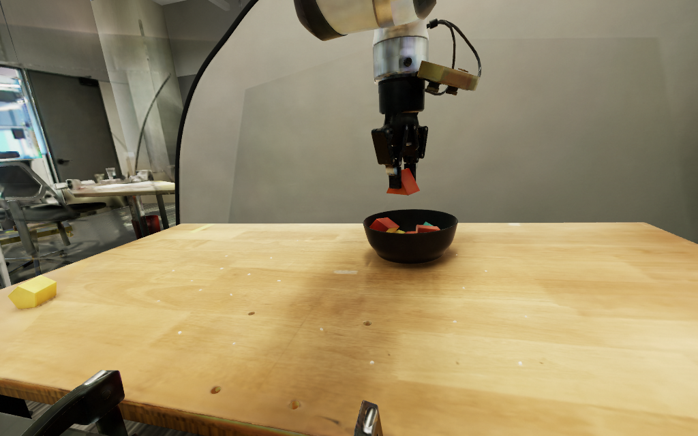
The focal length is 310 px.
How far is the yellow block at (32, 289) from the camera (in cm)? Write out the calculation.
True span ≈ 4.1 cm
Endpoints: (28, 280), (39, 304)
Span in the image = √((39 - 28)² + (304 - 280)²) = 26 px
Depth = focal length · true span / span in the image = 310 · 4.1 / 26 = 48.9 cm
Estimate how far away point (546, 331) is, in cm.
33.6
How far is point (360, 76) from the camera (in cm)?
101.0
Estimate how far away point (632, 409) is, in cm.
23.8
